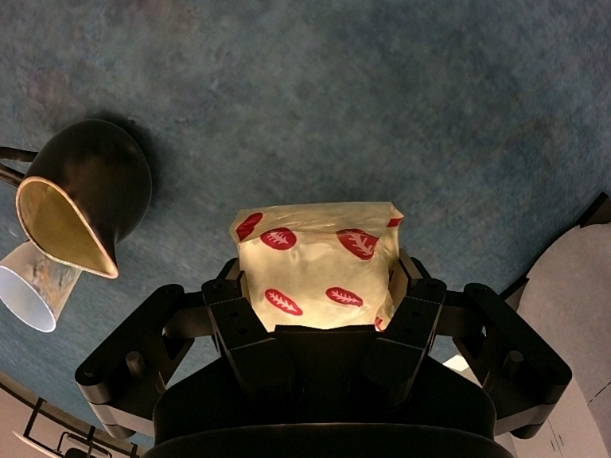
depth at the black pitcher at 70,219:
186 mm
measured depth of point 107,127:
155 mm
point 353,457 z distance from camera:
25 mm
farther from viewpoint point 384,99 vs point 386,259:
Point 384,99
distant one of point 531,17, point 521,361:
Point 531,17
sensor-to-point 217,210 distance:
213 mm
